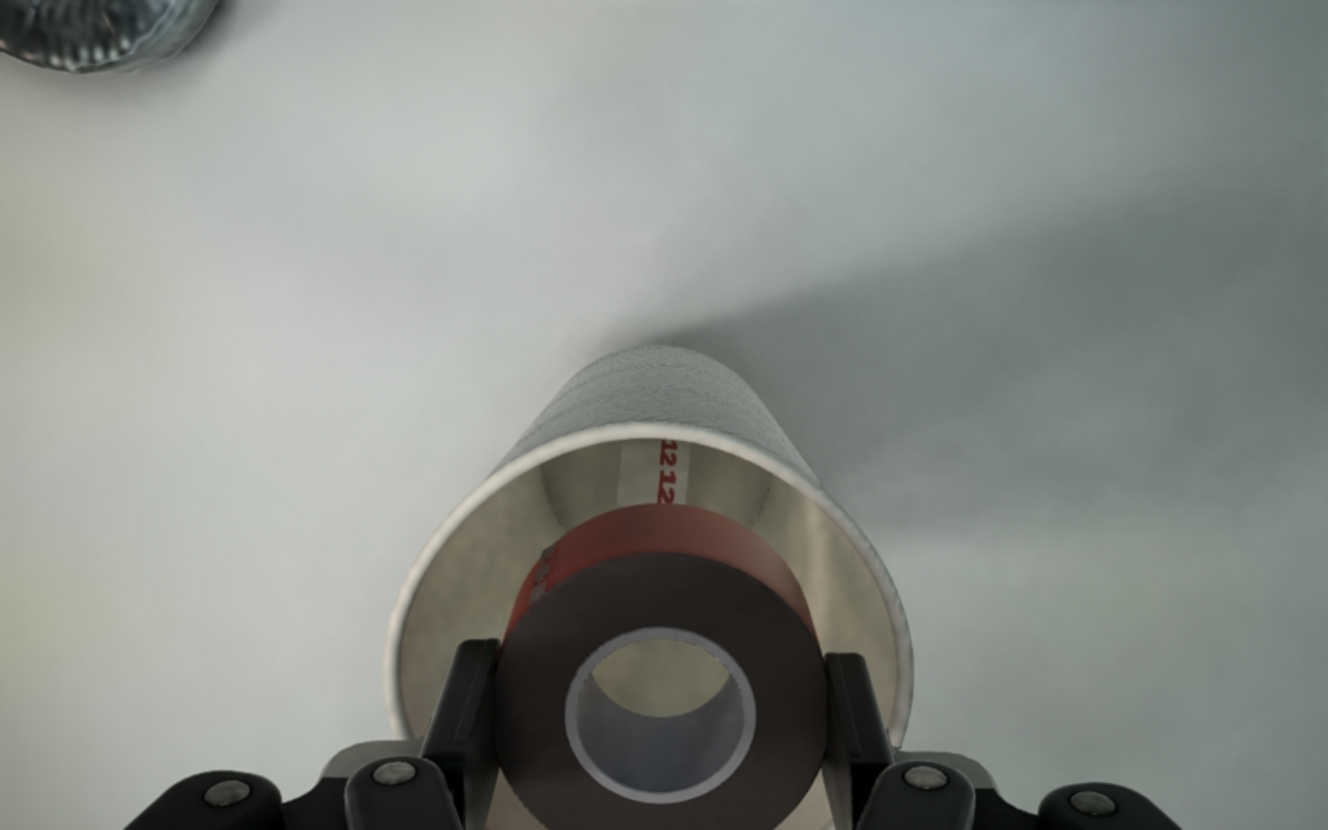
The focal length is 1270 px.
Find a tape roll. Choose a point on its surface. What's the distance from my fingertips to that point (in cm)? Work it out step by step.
Where the fingertips would meet: pixel (660, 697), depth ≈ 20.4 cm
Tape roll: pixel (752, 726), depth ≈ 19.4 cm
Forward = object depth - fingertip depth = 19.4 - 20.4 = -1.0 cm
Right of the fingertips ≈ 1.4 cm
Down from the fingertips ≈ 0.2 cm
Straight-line distance = sqrt(forward^2 + right^2 + down^2) = sqrt((-1.0)^2 + 1.4^2 + 0.2^2) = 1.7 cm
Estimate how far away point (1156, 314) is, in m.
0.332
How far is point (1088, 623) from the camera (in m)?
0.354
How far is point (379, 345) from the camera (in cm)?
33.5
